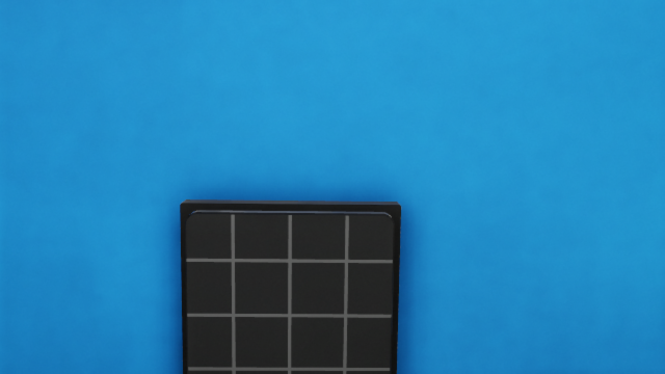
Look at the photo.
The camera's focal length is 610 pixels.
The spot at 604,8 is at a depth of 0.088 m.
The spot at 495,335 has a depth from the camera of 0.094 m.
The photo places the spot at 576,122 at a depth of 0.090 m.
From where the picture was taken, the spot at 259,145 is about 0.089 m away.
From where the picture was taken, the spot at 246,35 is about 0.087 m away.
